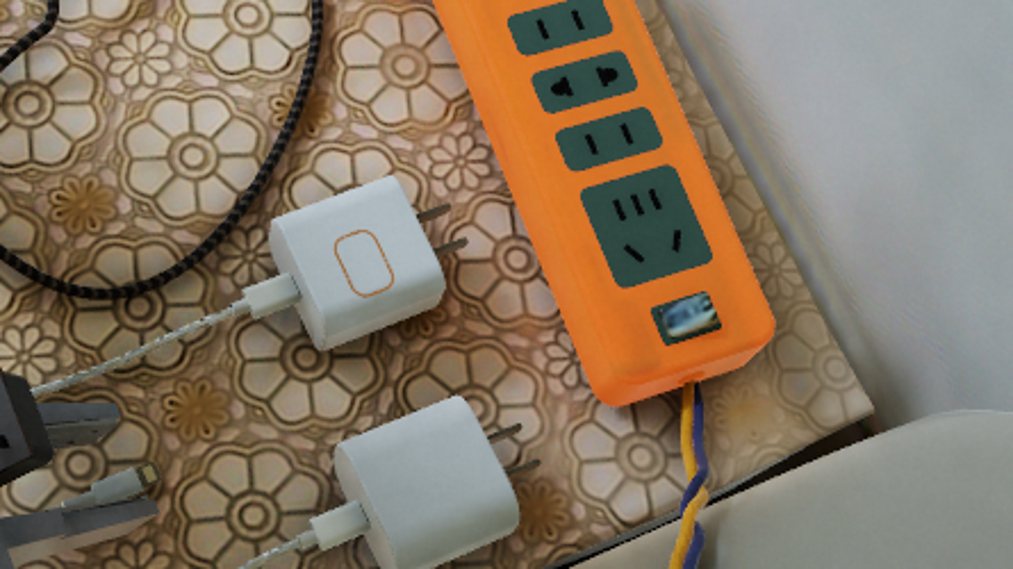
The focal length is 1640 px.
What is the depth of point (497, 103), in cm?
53.4
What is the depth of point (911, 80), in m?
0.499
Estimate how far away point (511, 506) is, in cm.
48.9
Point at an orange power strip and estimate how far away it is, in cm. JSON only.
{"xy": [567, 30], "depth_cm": 53.9}
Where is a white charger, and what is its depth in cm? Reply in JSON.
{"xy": [413, 488], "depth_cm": 48.4}
